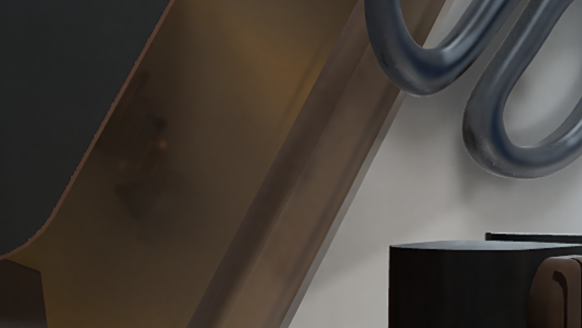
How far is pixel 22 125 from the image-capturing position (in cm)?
49.5

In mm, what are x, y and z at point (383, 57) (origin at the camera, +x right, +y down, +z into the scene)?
(16, -18, 105)

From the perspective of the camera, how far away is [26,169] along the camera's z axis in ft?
1.637

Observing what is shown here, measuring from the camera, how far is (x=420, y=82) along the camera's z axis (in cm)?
10.6

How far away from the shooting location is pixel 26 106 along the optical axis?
495mm

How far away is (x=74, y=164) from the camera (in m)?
0.511

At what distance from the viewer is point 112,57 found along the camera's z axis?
515 mm

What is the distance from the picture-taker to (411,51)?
4.12 inches

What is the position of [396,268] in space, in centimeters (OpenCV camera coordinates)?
(0.8, 0.8, 4.7)

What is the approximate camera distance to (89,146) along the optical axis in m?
0.514

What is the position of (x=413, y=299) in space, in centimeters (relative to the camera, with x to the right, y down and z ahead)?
(0.9, 1.0, 4.5)

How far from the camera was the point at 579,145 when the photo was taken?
12.1 centimetres
